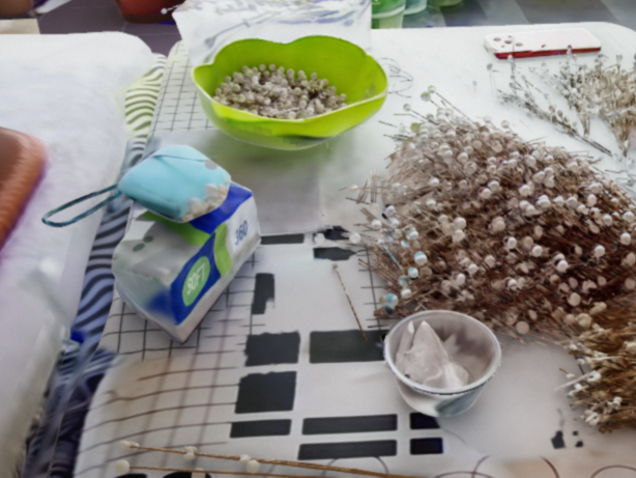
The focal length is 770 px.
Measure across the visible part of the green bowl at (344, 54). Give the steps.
Actual span ≈ 22.1 cm
Opposite edges: (198, 98), (389, 86)
Apparent span = √((389 - 198)² + (98 - 86)²) = 191 px
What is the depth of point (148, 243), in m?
0.620
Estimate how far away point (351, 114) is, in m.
0.854
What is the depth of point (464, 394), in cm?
53.9
